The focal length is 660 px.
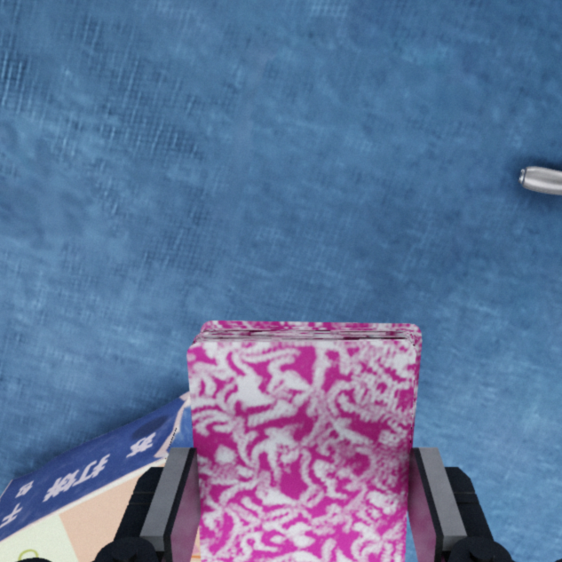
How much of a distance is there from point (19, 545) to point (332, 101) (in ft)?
0.647

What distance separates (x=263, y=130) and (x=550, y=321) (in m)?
0.136

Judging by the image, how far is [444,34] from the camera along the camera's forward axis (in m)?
0.231

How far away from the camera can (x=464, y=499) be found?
0.513 feet

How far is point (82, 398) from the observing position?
11.04 inches

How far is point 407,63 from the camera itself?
23.5 cm

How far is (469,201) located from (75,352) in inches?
6.62

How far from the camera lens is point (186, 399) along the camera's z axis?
0.267 m

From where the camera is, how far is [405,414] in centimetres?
17.0

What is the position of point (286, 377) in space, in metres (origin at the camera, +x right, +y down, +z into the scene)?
(0.001, 0.025, 0.167)

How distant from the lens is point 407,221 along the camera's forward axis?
252 mm

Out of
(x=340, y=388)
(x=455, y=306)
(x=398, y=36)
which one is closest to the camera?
(x=340, y=388)

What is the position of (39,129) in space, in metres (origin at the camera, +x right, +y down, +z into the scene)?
(-0.088, -0.055, 0.248)

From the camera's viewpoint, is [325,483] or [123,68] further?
[123,68]

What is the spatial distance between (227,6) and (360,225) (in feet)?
0.297

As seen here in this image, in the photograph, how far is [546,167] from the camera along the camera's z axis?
0.243 m

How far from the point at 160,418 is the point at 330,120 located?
133 mm

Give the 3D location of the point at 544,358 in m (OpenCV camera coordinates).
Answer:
(0.108, 0.032, 0.266)

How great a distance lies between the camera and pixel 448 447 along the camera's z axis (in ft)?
0.919

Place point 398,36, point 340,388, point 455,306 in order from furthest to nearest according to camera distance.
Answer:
point 455,306, point 398,36, point 340,388

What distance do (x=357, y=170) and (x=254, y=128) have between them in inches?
1.61

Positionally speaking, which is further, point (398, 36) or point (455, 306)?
point (455, 306)

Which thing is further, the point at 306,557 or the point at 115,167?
the point at 115,167
